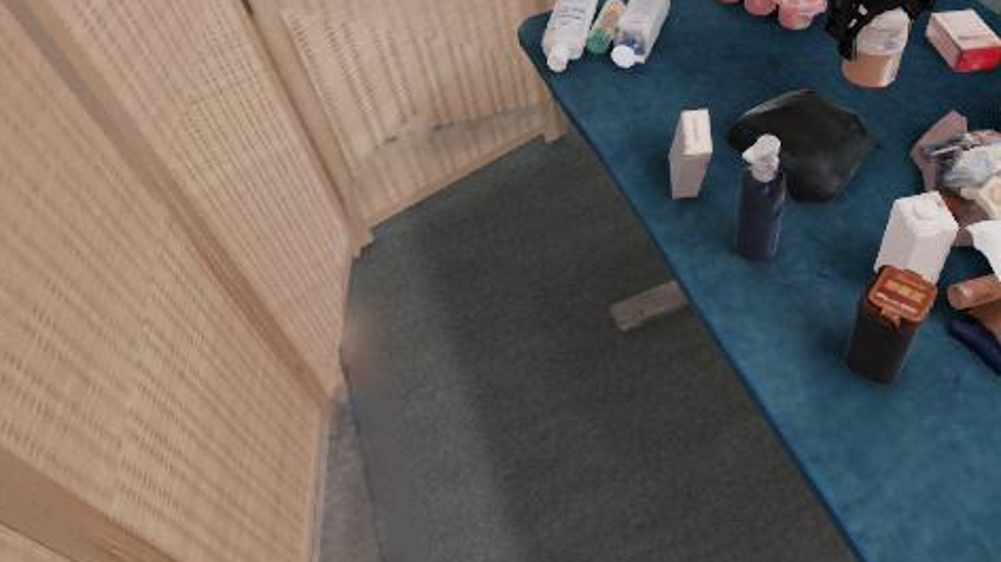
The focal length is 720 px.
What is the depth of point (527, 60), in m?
1.94
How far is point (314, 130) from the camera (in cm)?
167.1
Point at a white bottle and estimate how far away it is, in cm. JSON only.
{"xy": [652, 9], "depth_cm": 117.7}
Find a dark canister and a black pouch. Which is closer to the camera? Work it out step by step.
Dark canister: pixel (896, 308), depth ≈ 67.7 cm
Black pouch: pixel (834, 132), depth ≈ 94.4 cm
Comparison: 67.7 < 94.4
Answer: dark canister
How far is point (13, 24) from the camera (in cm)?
81.6
